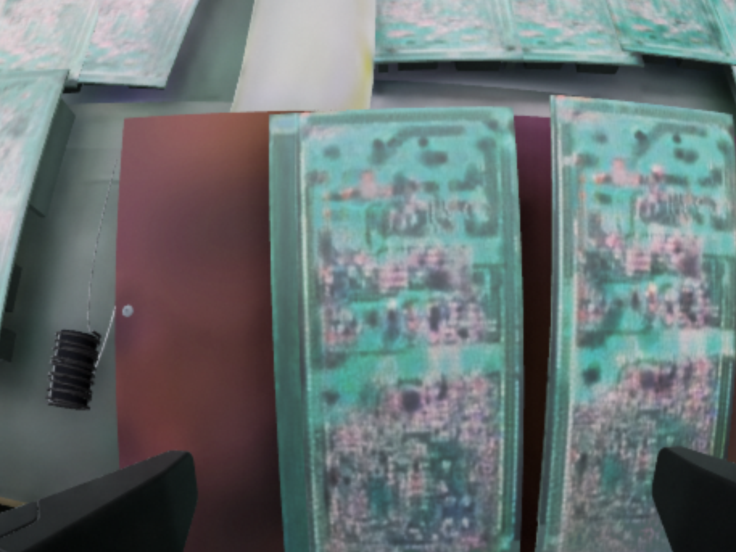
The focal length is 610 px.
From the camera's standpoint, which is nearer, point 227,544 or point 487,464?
point 487,464

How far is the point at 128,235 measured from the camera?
19.4cm

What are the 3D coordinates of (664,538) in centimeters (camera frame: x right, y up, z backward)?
(9.2, -8.1, -16.3)

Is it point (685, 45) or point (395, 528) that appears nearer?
point (395, 528)

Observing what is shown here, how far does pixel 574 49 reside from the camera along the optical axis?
247 mm

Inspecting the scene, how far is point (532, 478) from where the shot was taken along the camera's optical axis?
18.7 centimetres

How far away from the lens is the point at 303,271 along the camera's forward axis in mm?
170

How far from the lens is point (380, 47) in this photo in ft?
0.814

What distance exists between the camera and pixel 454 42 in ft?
0.813

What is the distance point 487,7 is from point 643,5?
0.260 feet

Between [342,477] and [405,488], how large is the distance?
0.72 inches

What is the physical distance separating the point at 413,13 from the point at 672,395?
0.189 metres

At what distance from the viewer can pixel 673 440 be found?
0.537 ft

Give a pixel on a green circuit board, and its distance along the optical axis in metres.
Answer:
[355, 409], 0.168 metres

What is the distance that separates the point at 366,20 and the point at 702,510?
21.8 centimetres

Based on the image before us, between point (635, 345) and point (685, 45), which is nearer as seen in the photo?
point (635, 345)

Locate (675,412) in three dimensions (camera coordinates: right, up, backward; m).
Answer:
(0.092, -0.040, -0.164)

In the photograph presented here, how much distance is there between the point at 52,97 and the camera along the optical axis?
242 mm
